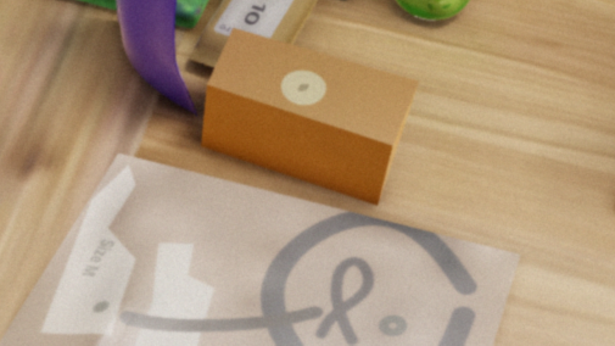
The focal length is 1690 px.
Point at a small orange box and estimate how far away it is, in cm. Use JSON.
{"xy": [279, 111], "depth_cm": 125.8}
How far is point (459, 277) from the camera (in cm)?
125.5
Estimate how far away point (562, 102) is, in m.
1.363
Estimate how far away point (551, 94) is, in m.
1.368
